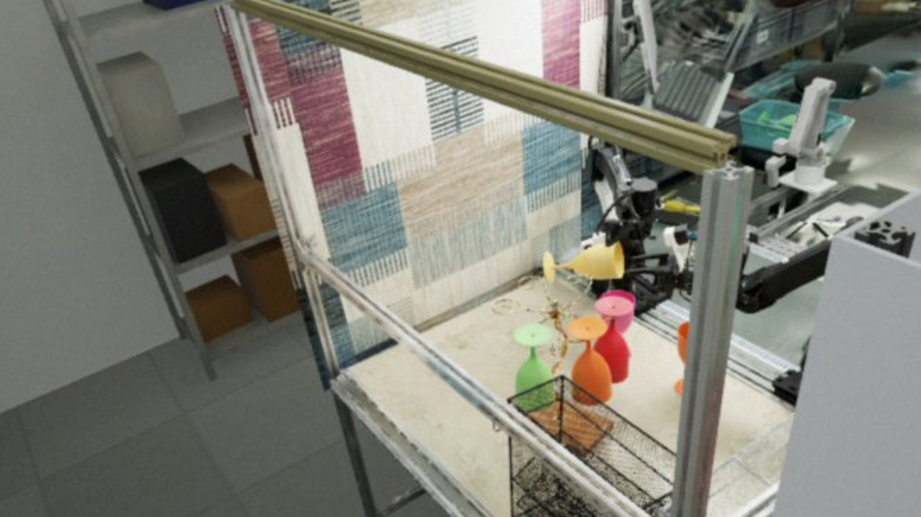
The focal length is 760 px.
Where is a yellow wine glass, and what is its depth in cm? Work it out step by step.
Position in the image: (610, 268)
Edge pixels: (543, 265), (624, 259)
Apparent span = √((624 − 543)² + (265 − 259)²) = 81 px
Actual span ≈ 18.2 cm
Depth = focal length × actual span ÷ apparent span = 760 × 18.2 ÷ 81 = 170.8 cm
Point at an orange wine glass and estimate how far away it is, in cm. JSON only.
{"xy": [588, 367], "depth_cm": 150.1}
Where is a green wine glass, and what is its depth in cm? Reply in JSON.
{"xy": [541, 336], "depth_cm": 147.2}
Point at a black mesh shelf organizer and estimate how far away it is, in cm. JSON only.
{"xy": [534, 496], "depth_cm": 134.3}
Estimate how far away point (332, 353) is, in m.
2.033
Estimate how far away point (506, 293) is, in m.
2.313
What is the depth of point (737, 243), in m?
0.685
